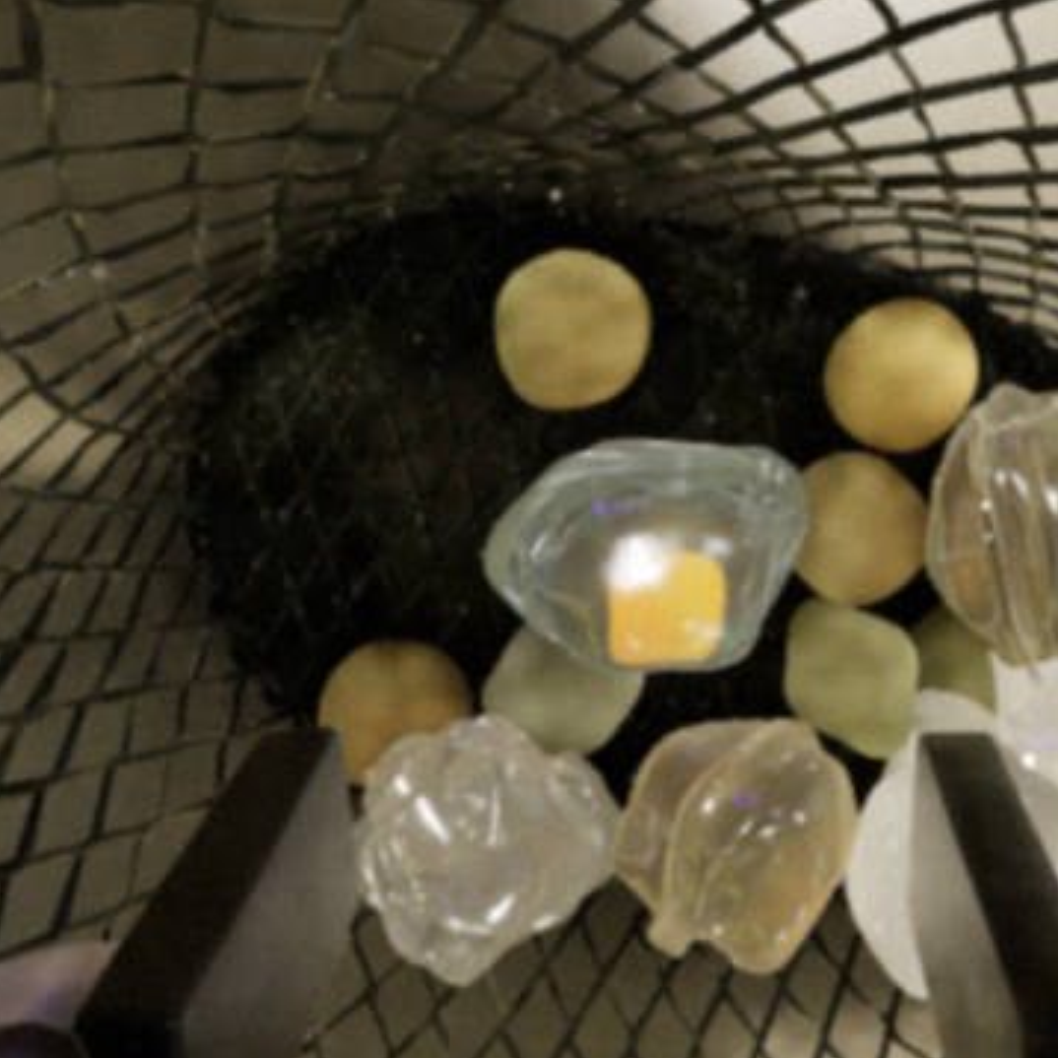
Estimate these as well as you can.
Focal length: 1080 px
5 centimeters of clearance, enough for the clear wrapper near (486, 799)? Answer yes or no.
Yes
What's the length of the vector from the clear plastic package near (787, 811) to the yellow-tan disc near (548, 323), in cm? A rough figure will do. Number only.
8
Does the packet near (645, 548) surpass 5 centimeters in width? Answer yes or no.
No
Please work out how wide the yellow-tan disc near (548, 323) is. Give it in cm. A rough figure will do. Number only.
2
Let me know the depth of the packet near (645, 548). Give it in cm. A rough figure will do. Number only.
15
